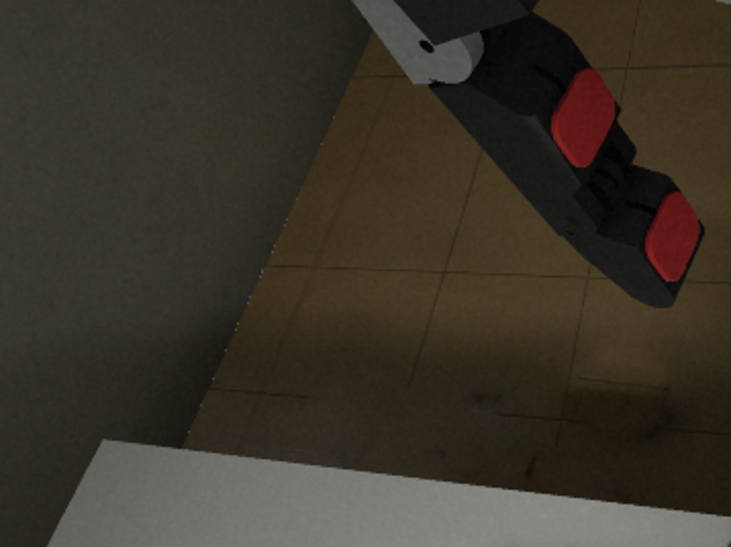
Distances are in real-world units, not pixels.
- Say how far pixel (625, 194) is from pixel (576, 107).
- 0.06 meters
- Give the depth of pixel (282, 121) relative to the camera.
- 2.21 meters
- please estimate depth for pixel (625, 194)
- 0.34 meters
